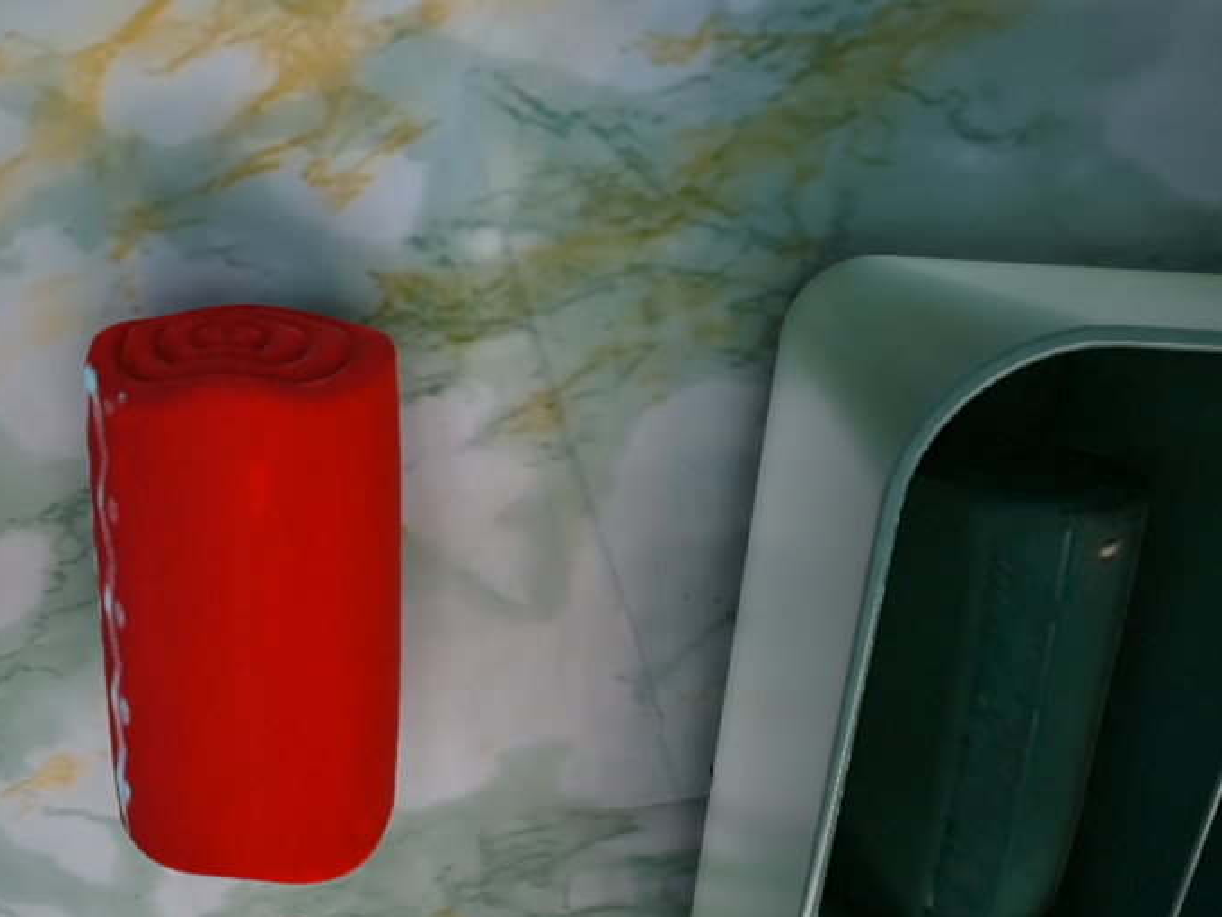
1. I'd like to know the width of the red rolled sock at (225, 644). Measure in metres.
0.050 metres
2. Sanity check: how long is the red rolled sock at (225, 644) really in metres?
0.098 metres
